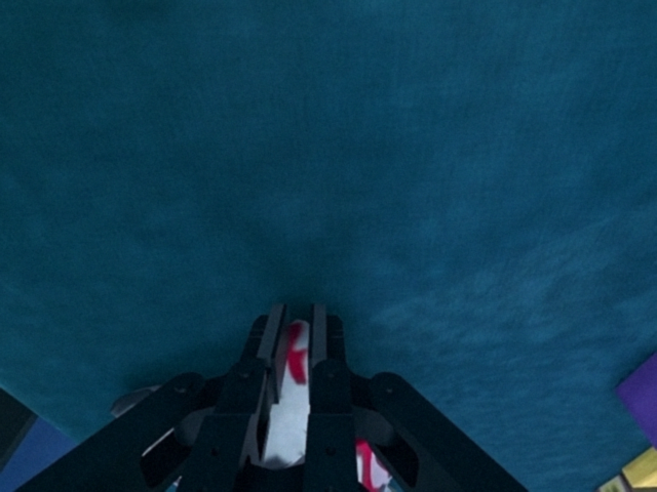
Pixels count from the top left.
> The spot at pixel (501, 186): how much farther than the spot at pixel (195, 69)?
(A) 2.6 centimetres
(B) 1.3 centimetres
A
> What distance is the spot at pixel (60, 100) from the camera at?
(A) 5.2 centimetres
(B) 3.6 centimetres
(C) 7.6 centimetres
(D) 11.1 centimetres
D
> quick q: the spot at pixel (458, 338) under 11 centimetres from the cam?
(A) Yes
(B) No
B
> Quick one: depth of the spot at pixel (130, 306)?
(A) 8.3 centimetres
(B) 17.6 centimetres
B
